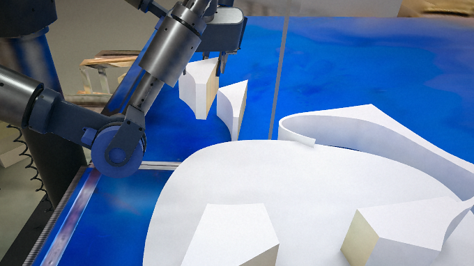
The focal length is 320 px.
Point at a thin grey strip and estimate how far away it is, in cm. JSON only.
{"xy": [285, 32], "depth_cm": 72.6}
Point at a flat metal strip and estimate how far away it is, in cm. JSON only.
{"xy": [74, 212], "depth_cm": 82.8}
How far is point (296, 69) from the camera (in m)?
1.611
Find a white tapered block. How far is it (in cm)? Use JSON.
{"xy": [230, 108], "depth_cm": 109.5}
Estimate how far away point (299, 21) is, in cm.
236.3
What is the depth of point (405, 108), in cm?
127.7
